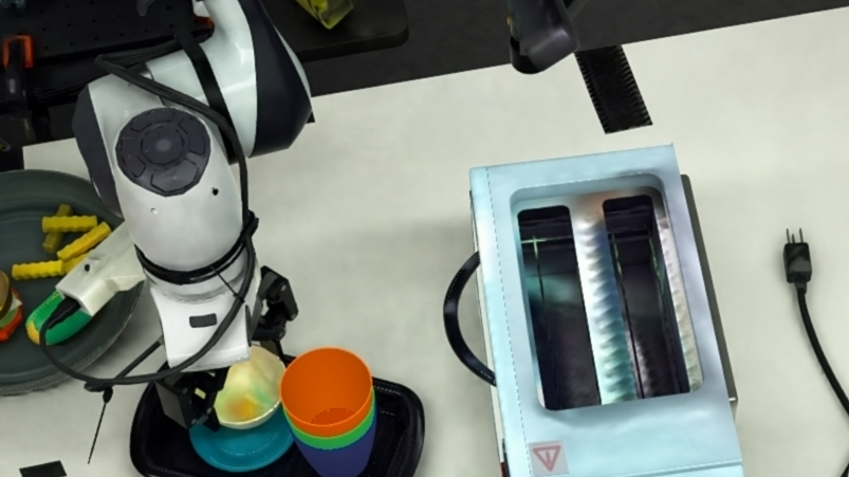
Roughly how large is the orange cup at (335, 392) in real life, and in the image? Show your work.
Real span: about 7.9 cm
Opposite edges: (279, 392), (371, 392)
Span in pixels = 371 - 279 = 92 px
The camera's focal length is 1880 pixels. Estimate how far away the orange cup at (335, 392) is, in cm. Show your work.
Depth = focal length * real span / span in pixels = 1880 * 7.9 / 92 = 161.4 cm
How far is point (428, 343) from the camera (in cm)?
173.8
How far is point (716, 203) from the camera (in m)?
1.82
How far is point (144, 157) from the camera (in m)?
1.36
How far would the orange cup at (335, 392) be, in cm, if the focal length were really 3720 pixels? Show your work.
Depth = focal length * real span / span in pixels = 3720 * 7.9 / 92 = 319.4 cm
